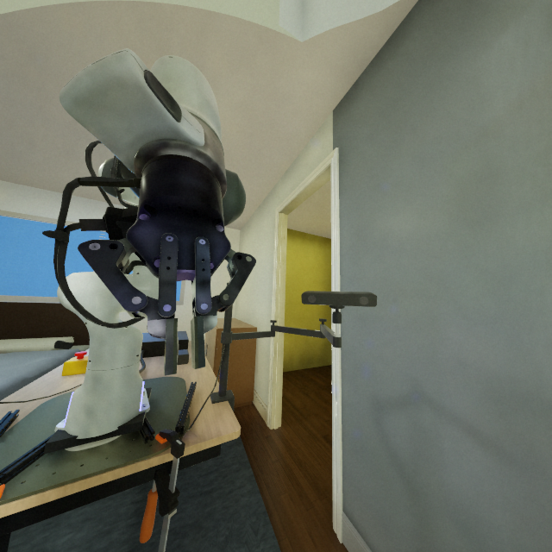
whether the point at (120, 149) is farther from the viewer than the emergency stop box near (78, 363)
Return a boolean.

false

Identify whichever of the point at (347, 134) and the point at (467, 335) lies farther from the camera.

point at (347, 134)

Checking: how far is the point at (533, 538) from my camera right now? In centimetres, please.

42.1

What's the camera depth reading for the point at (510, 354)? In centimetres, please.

47.6

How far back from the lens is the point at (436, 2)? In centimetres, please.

71.8

